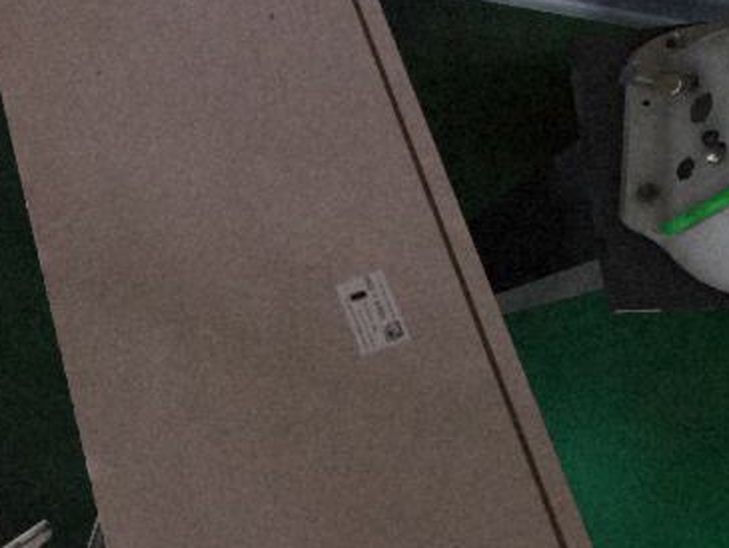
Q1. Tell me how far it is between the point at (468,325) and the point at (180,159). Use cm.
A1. roughly 27.0 cm

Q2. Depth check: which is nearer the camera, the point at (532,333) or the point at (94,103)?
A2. the point at (94,103)

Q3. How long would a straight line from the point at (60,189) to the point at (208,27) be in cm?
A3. roughly 19.9 cm

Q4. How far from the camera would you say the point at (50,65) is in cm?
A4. roughly 48.2 cm

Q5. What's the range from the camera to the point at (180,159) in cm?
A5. roughly 49.2 cm

